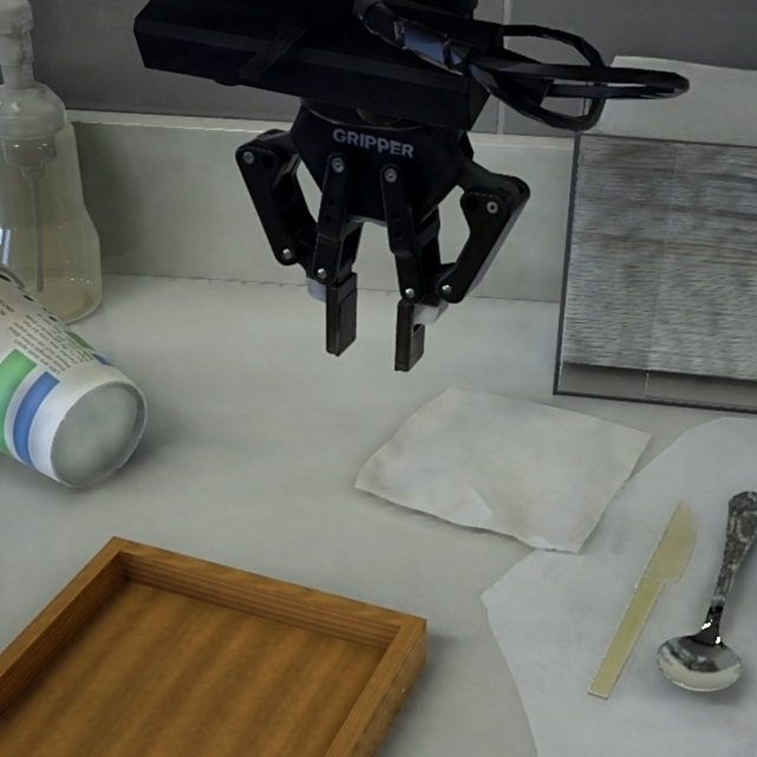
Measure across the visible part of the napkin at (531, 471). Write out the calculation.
Physical span: about 12.2 cm
Endpoints: (398, 431), (612, 496)
Span in the image = sqrt((612 - 398)^2 + (496 - 431)^2) = 224 px
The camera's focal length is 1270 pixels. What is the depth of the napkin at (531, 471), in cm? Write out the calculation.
Distance = focal length * physical span / span in the image = 1270 * 12.2 / 224 = 69.2 cm
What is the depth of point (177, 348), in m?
0.76
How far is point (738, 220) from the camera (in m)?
0.67
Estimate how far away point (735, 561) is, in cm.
59.3
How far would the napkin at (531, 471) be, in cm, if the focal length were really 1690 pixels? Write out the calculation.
Distance = focal length * physical span / span in the image = 1690 * 12.2 / 224 = 92.0 cm
